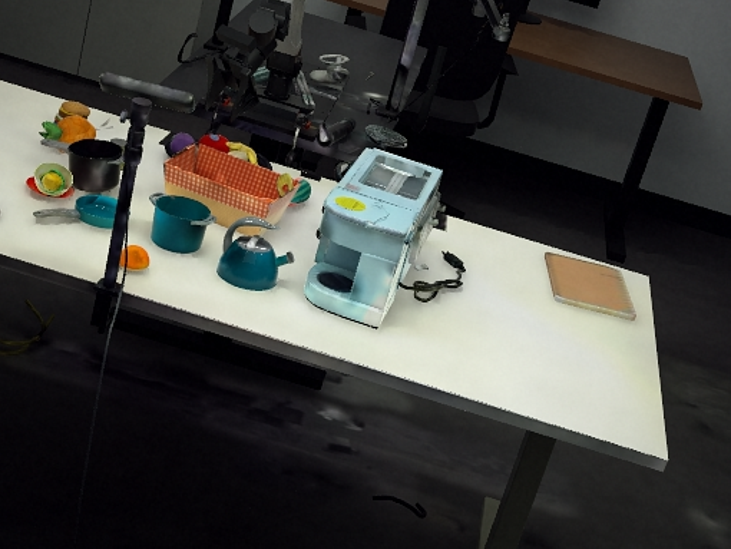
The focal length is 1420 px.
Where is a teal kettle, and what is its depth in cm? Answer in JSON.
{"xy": [251, 274], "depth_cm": 280.4}
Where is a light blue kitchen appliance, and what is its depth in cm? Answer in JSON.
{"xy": [366, 245], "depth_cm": 275.1}
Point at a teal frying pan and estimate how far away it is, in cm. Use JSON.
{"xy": [98, 214], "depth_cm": 295.1}
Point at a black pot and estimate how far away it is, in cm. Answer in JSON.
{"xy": [101, 168], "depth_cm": 300.9}
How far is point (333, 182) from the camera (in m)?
3.48
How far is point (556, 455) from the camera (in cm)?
413.9
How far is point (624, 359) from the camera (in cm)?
298.1
